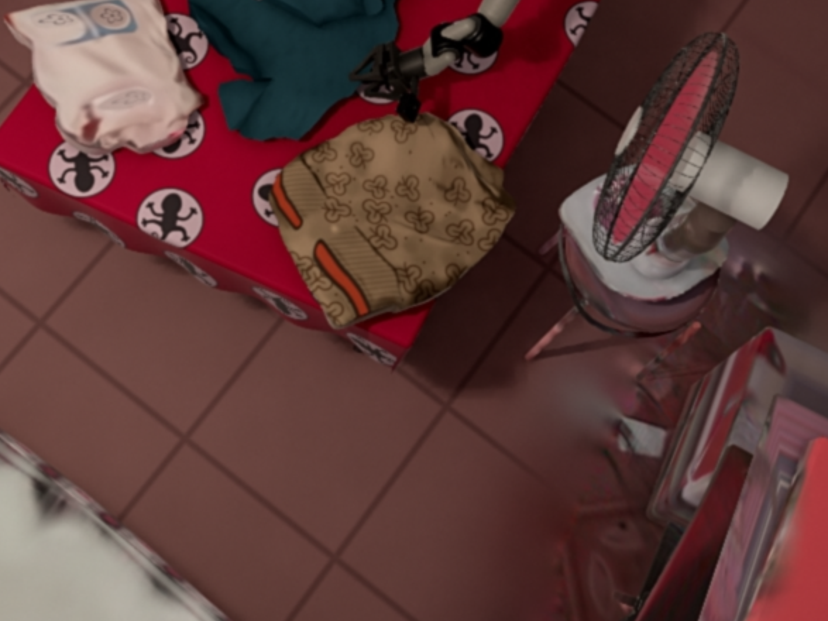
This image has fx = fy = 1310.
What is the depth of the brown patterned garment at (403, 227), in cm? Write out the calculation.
Actual span ≈ 35.5 cm
Opposite edges: (350, 127), (439, 294)
Span in the image = sqrt((439 - 350)^2 + (294 - 127)^2) = 189 px
Distance from the camera = focal length * actual span / span in the image = 1310 * 35.5 / 189 = 246.1 cm
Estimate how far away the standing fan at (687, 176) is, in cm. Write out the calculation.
Actual span ≈ 27.3 cm
Opposite edges: (626, 129), (755, 228)
Span in the image = sqrt((755 - 626)^2 + (228 - 129)^2) = 163 px
Distance from the camera = focal length * actual span / span in the image = 1310 * 27.3 / 163 = 219.4 cm
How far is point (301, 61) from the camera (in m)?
2.47
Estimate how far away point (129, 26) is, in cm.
239.0
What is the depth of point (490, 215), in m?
2.41
